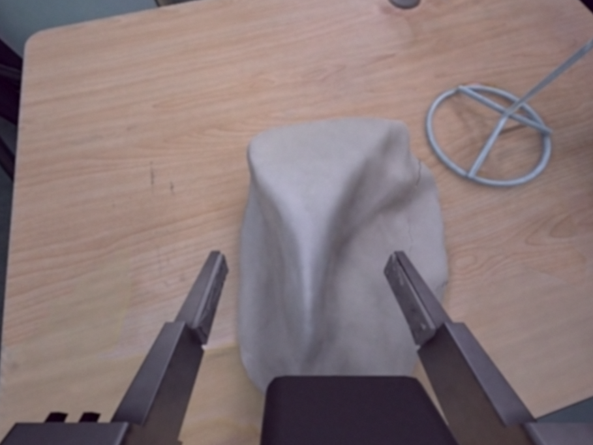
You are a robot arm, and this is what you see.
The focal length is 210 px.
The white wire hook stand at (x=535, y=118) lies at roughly 257mm from the camera.
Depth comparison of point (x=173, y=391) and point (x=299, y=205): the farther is point (x=299, y=205).
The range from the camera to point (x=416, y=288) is 88mm.
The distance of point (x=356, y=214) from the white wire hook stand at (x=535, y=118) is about 295mm.
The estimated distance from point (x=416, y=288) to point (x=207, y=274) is 92mm.
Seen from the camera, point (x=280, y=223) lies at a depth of 106mm.
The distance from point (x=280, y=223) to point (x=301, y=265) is 25mm.
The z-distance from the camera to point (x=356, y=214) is 144mm.
